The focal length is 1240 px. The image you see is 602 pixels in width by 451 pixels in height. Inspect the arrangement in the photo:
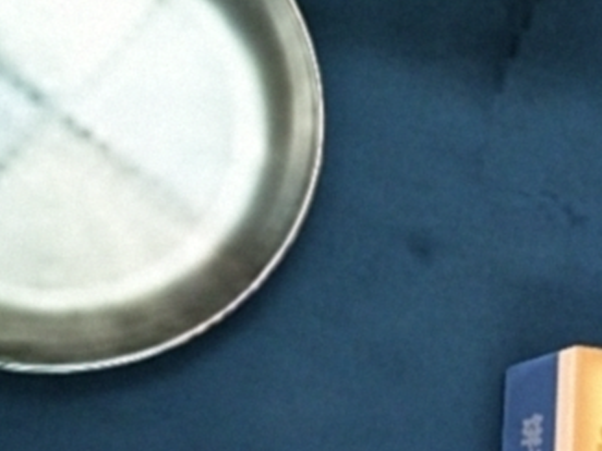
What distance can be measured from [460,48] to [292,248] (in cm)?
8.1

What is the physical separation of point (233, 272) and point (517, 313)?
84 millimetres

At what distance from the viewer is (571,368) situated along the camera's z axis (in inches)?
11.91

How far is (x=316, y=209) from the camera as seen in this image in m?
0.346

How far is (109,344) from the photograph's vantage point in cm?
31.7

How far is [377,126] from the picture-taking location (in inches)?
14.01

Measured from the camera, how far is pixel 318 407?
0.334 m

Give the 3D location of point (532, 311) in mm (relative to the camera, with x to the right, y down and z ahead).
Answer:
(67, 25, 353)

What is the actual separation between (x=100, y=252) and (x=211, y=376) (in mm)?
43

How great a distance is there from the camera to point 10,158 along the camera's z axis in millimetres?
329

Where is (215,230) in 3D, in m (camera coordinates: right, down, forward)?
(-0.023, 0.001, 0.336)

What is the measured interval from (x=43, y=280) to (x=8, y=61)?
2.32 inches

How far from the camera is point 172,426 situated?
324 mm

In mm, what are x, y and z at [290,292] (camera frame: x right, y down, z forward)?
(-3, 18, 339)

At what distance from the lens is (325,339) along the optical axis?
1.110 ft

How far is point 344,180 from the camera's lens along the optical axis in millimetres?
350
